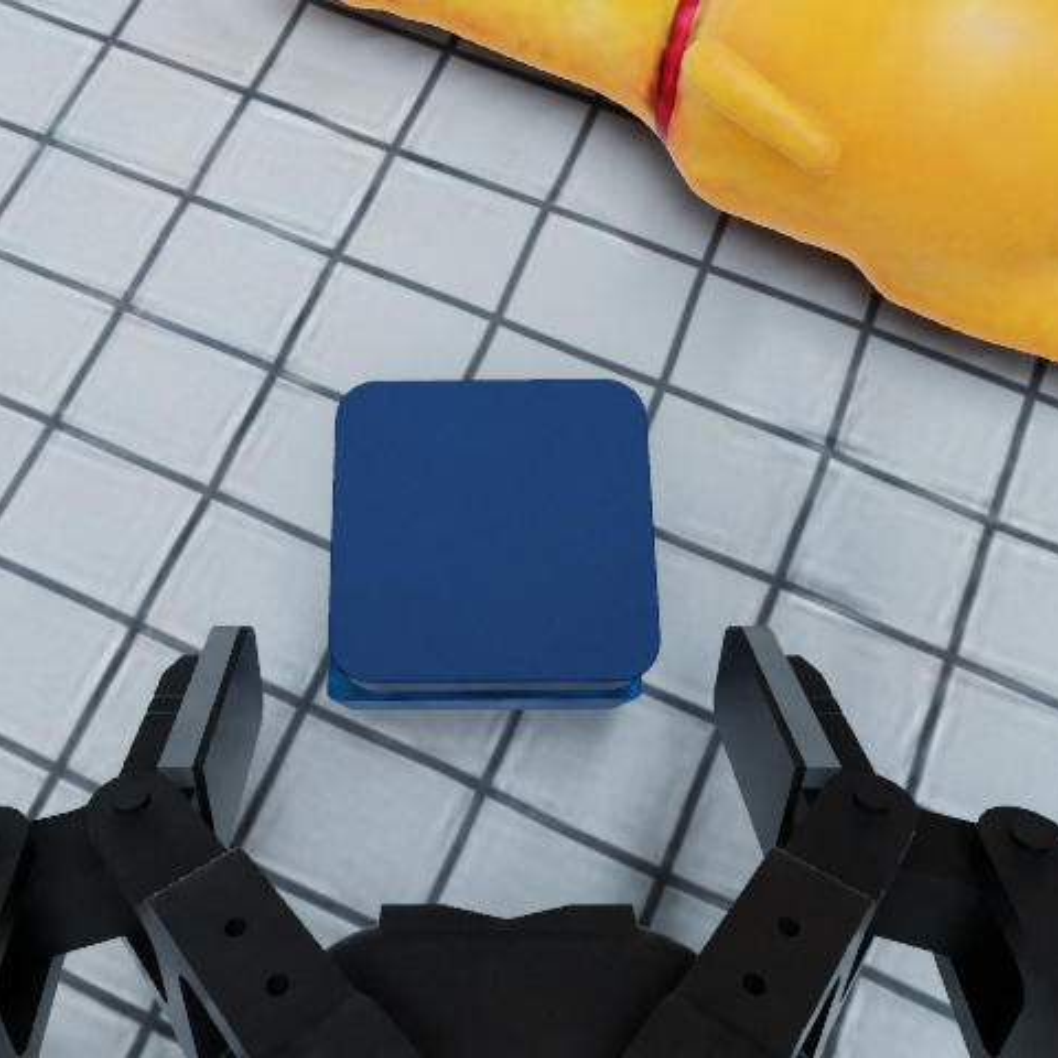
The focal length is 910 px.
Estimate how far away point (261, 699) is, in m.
0.170
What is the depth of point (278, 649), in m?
0.226
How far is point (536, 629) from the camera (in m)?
0.175
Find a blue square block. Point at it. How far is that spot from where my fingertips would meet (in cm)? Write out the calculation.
Where the fingertips would meet: pixel (488, 645), depth ~ 17.3 cm
Blue square block: pixel (446, 488), depth ~ 18.2 cm
Forward = object depth - fingertip depth = 18.2 - 17.3 = 0.9 cm
Right of the fingertips ~ -0.8 cm
Down from the fingertips ~ -3.0 cm
Straight-line distance = sqrt(forward**2 + right**2 + down**2) = sqrt(0.9**2 + (-0.8)**2 + (-3.0)**2) = 3.2 cm
